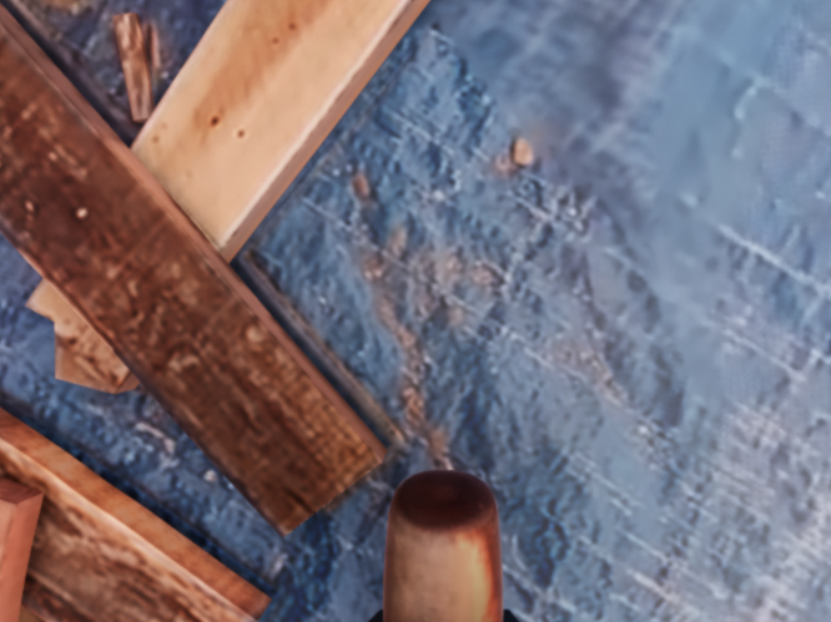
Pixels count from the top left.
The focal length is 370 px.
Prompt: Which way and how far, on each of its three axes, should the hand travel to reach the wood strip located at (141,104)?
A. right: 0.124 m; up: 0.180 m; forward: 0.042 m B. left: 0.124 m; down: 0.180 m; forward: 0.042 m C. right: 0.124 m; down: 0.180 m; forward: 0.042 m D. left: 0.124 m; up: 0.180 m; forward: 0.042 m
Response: D. left: 0.124 m; up: 0.180 m; forward: 0.042 m

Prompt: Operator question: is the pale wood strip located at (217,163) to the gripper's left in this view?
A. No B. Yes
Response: B. Yes

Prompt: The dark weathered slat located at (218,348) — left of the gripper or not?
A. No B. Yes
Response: B. Yes

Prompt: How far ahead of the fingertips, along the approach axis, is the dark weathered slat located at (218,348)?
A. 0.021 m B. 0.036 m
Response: A. 0.021 m

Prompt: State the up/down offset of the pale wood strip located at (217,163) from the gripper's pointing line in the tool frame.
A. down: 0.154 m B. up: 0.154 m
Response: B. up: 0.154 m

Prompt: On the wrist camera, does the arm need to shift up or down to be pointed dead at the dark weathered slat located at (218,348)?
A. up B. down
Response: A. up

